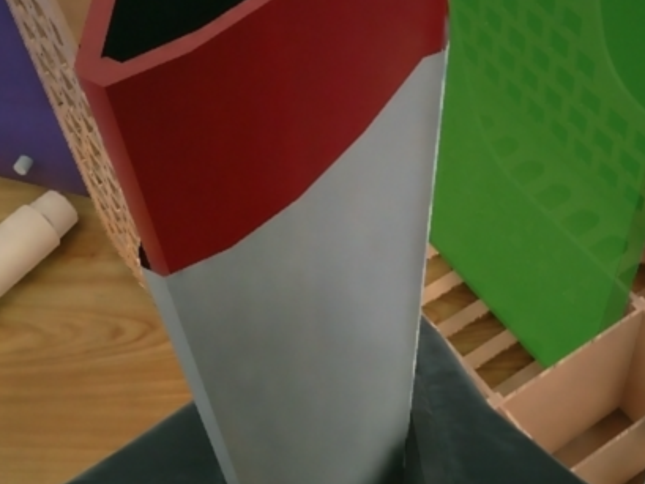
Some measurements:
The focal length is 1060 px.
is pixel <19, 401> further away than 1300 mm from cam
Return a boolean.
false
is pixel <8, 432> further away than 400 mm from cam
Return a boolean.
true
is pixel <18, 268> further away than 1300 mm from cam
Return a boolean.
false
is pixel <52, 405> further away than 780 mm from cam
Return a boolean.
false
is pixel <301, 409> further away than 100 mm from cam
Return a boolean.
false
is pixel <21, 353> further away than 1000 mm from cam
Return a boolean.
false
